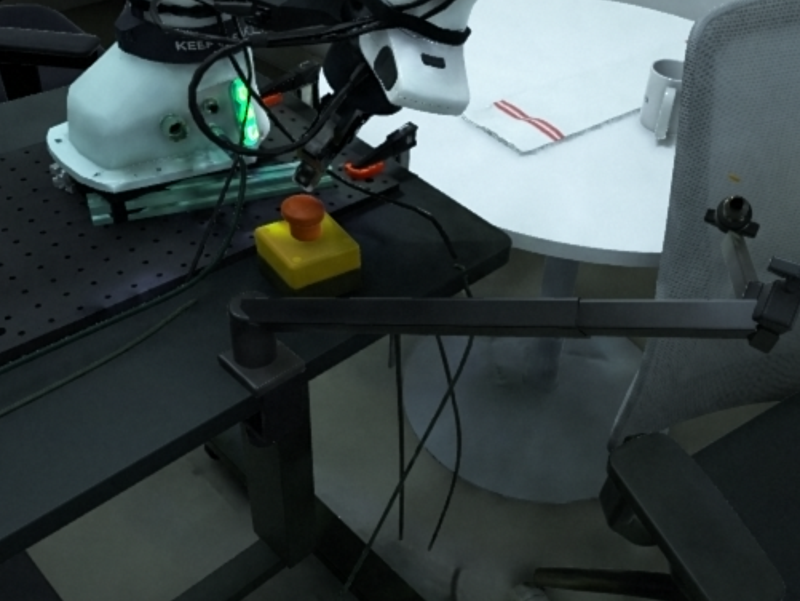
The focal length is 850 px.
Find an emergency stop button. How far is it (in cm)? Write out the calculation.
Position in the image: (316, 240)
Opposite edges: (272, 285), (341, 227)
Size in pixels = √((341 − 272)² + (285 − 227)²) = 90 px
True size ≈ 8.8 cm
Distance = focal length × true size ÷ size in pixels = 850 × 8.8 ÷ 90 = 83.1 cm
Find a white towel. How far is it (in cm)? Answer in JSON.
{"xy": [516, 119], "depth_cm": 133.1}
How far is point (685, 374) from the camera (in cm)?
117.2
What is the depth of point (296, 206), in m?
0.788
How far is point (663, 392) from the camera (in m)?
1.163
